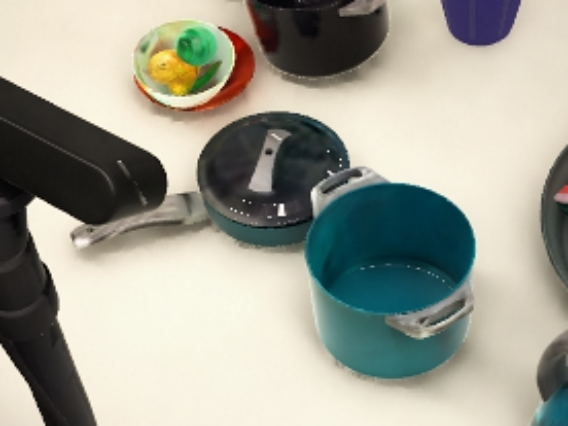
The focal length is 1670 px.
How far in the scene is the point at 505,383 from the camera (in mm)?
1130

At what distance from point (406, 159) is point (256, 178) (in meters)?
0.129

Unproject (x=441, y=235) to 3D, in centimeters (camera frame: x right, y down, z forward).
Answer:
(10.9, 1.6, 116.2)

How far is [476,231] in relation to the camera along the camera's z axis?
1.219 m

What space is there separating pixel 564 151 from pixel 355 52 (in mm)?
189

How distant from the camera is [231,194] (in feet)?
3.964

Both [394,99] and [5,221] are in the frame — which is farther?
[394,99]

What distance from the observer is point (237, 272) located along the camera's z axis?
3.964 feet

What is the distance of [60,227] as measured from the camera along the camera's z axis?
1248 mm

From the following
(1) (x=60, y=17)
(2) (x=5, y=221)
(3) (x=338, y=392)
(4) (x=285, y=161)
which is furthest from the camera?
(1) (x=60, y=17)

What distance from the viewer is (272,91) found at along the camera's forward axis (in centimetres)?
132.6

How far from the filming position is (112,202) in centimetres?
71.2

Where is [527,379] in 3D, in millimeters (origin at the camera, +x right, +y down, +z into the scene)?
(164, 112, 1131)

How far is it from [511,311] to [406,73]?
0.249 metres

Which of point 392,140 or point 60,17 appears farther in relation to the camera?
point 60,17

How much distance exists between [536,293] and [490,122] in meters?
0.168

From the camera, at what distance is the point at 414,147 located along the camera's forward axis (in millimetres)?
1277
